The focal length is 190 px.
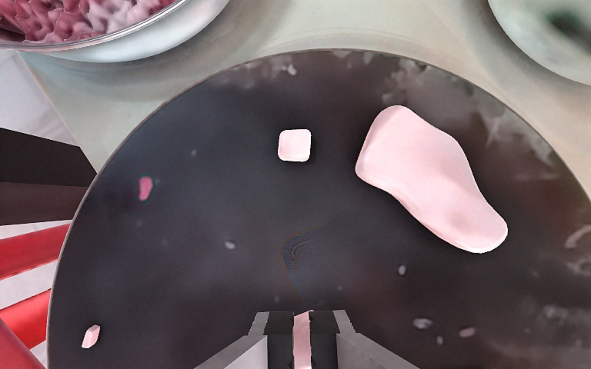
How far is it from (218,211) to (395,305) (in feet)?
0.355

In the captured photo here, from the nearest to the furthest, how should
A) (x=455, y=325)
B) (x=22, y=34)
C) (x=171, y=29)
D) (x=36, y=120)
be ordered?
(x=455, y=325) → (x=171, y=29) → (x=22, y=34) → (x=36, y=120)

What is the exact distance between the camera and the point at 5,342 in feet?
0.573

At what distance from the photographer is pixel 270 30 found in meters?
0.156

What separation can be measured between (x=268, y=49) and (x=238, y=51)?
0.025m

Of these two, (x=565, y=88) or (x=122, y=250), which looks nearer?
(x=122, y=250)

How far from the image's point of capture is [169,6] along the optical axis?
0.107 meters

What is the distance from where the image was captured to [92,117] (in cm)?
15.2

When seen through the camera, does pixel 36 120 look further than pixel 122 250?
Yes

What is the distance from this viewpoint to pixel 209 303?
0.337 feet

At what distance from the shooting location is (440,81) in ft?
0.366

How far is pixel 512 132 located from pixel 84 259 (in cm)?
25.1

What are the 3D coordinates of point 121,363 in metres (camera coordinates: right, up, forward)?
(-0.092, -0.094, 0.101)

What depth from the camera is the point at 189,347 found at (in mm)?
101

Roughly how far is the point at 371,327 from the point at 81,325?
0.509ft

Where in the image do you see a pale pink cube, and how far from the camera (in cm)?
(292, 150), 9.8 cm

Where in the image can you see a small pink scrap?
[91, 334]

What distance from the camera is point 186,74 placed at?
154 millimetres

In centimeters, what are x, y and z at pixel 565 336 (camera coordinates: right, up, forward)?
(14.2, -8.0, 10.0)
